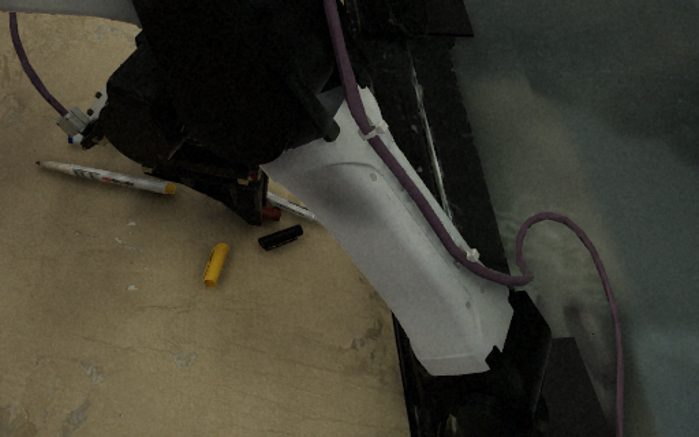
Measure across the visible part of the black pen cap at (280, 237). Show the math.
Actual size ≈ 4.2 cm
Opposite edges: (260, 245), (303, 230)
Apparent size = √((303 - 260)² + (245 - 230)²) = 46 px
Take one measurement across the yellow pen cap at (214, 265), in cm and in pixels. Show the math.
Actual size ≈ 4.1 cm
Opposite edges: (207, 285), (223, 243)
Apparent size = √((223 - 207)² + (285 - 243)²) = 45 px
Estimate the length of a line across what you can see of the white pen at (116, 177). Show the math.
Actual size ≈ 13.3 cm
Opposite edges: (37, 162), (174, 189)
Apparent size = √((174 - 37)² + (189 - 162)²) = 140 px
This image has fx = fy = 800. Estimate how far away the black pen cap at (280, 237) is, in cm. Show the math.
Depth = focal length · actual size / apparent size = 800 · 4.2 / 46 = 73.0 cm
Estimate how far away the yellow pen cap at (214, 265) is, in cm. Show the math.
Depth = focal length · actual size / apparent size = 800 · 4.1 / 45 = 72.9 cm
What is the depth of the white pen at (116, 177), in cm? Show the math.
Depth = focal length · actual size / apparent size = 800 · 13.3 / 140 = 76.0 cm
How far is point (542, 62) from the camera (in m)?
0.960
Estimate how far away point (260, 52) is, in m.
0.386
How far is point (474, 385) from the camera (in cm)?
51.7
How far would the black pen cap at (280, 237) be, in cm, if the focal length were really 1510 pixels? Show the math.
Depth = focal length · actual size / apparent size = 1510 · 4.2 / 46 = 137.9 cm
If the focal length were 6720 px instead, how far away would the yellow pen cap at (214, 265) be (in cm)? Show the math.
Depth = focal length · actual size / apparent size = 6720 · 4.1 / 45 = 612.3 cm
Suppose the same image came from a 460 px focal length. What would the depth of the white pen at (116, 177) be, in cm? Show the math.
Depth = focal length · actual size / apparent size = 460 · 13.3 / 140 = 43.7 cm
